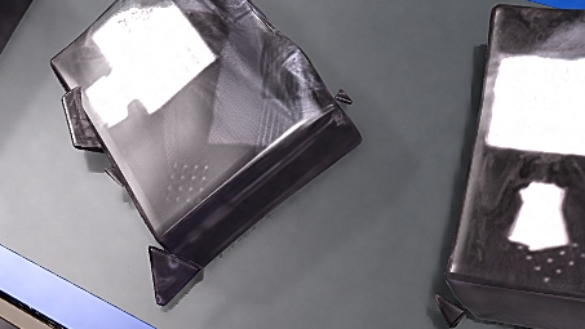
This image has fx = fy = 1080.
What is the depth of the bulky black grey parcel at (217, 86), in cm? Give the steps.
True span ~ 24.8 cm
Edge pixels: (110, 176), (283, 33)
Span in pixels = sqrt((283 - 110)**2 + (176 - 33)**2) = 224 px
Depth = focal length * true span / span in pixels = 1080 * 24.8 / 224 = 119.6 cm
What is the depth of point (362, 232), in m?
1.163
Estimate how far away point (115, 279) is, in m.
1.265
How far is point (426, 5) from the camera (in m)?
1.244
